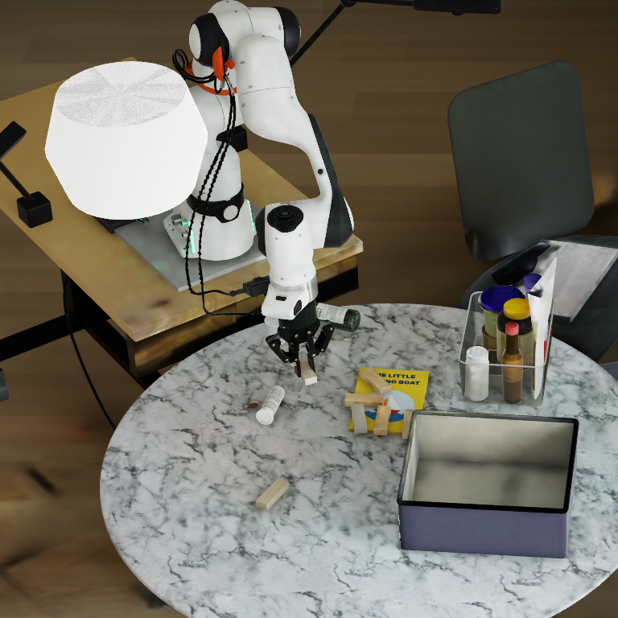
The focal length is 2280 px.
As seen in the photo, which lies farther from the camera: the red cap bottle @ (511, 344) or the point at (482, 187)?
The point at (482, 187) is farther.
How far is the open box @ (512, 484) from where the picture was taken? Report lengths in feet.
Maybe 13.9 feet.
For this image, determine the depth of the white pouch @ (541, 297). Report lengths in feet.
About 14.2 feet from the camera.
How far does the camera sit from the point at (410, 544)? Report lengths in feet.
Around 13.4 feet.
how far is it the open box @ (512, 484) to the red cap bottle @ (511, 344)
Report lengths in feet.
I get 0.9 feet.
Compute the depth of the point at (428, 480) in camera coordinates. Report lengths in feet.
Roughly 14.0 feet from the viewpoint.
Is the separation between the point at (223, 179) and the camera under 31 feet? Yes or no?
yes
Any idea how far the white pouch @ (541, 297) is from the point at (428, 480)? Report lengths in feet.
Around 1.3 feet, point to point.
